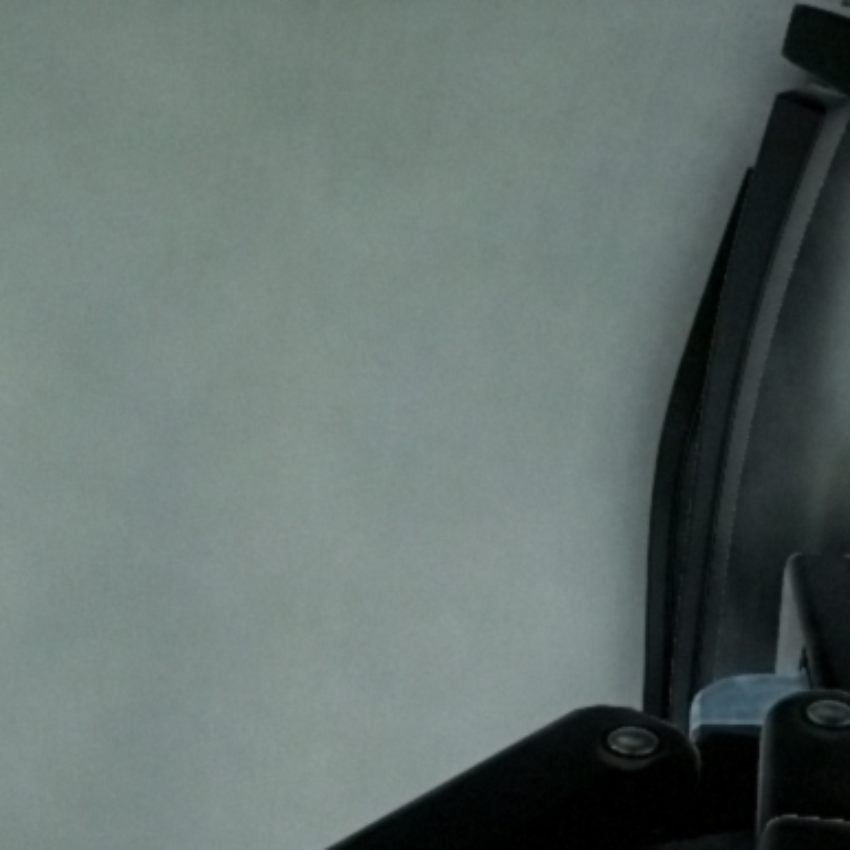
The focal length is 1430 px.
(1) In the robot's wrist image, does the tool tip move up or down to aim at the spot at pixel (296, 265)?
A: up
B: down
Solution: A
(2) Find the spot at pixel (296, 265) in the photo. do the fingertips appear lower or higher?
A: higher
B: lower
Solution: B
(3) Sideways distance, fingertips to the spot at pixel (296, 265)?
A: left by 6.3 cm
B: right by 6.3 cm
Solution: A
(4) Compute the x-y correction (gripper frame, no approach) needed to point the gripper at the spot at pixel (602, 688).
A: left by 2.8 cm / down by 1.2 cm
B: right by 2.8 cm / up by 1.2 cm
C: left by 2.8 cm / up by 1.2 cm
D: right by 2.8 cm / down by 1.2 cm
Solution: A
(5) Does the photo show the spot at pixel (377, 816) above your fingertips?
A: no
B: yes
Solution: A
